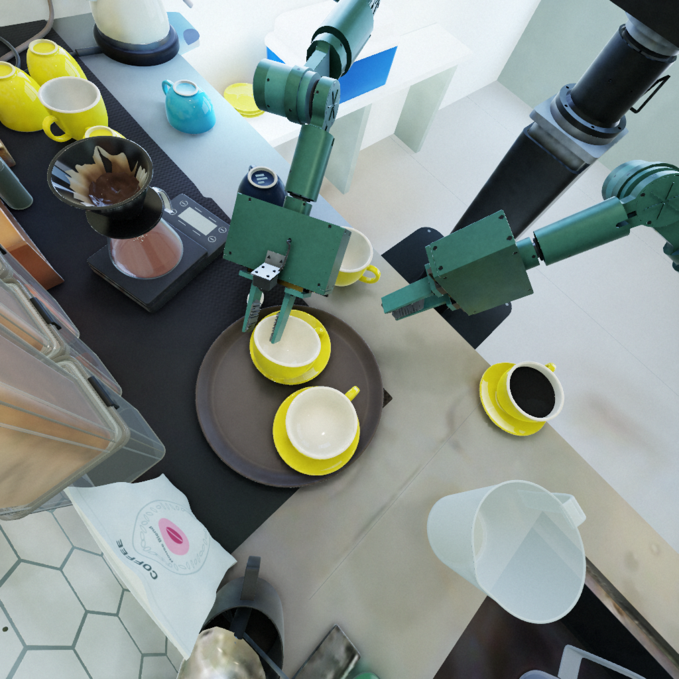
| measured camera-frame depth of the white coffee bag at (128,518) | 313mm |
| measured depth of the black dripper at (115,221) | 452mm |
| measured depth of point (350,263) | 636mm |
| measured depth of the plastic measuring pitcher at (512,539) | 465mm |
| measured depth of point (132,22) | 701mm |
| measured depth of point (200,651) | 324mm |
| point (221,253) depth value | 612mm |
